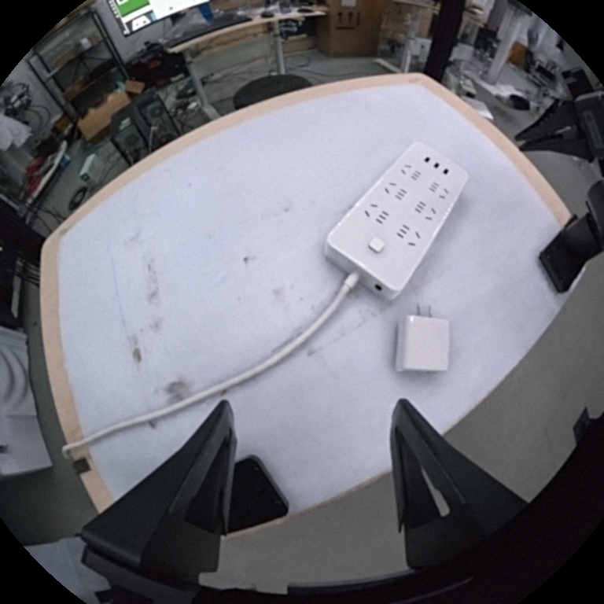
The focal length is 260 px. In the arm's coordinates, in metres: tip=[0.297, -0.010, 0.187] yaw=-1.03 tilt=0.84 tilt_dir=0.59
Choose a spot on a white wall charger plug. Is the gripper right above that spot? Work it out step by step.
White wall charger plug: pixel (414, 331)
Where the gripper would land: (313, 392)
Error right in the picture ~ 0.090 m
Error up in the picture ~ 0.050 m
Picture right, in the arm's axes = (cos(yaw), sin(yaw)) = (cos(-1.03), sin(-1.03)) = (0.515, -0.857)
Picture up, in the arm's axes = (-sin(yaw), cos(yaw)) = (0.857, 0.515)
Move = error right * picture right + error up * picture up = 0.090 * (0.515, -0.857) + 0.050 * (0.857, 0.515) = (0.089, -0.051) m
Goal = tip + move = (0.297, -0.010) + (0.089, -0.051) = (0.386, -0.061) m
Length of the move = sqrt(0.089**2 + (-0.051)**2) = 0.103 m
Lined up (within 0.02 m)? 0.103 >= 0.02, so no
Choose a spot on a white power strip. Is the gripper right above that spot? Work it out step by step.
White power strip: pixel (403, 209)
Where the gripper would land: (313, 392)
Error right in the picture ~ 0.097 m
Error up in the picture ~ 0.176 m
Picture right, in the arm's axes = (cos(yaw), sin(yaw)) = (cos(-1.03), sin(-1.03)) = (0.515, -0.857)
Picture up, in the arm's axes = (-sin(yaw), cos(yaw)) = (0.857, 0.515)
Move = error right * picture right + error up * picture up = 0.097 * (0.515, -0.857) + 0.176 * (0.857, 0.515) = (0.201, 0.008) m
Goal = tip + move = (0.297, -0.010) + (0.201, 0.008) = (0.498, -0.002) m
Length of the move = sqrt(0.201**2 + 0.008**2) = 0.201 m
Lined up (within 0.02 m)? 0.201 >= 0.02, so no
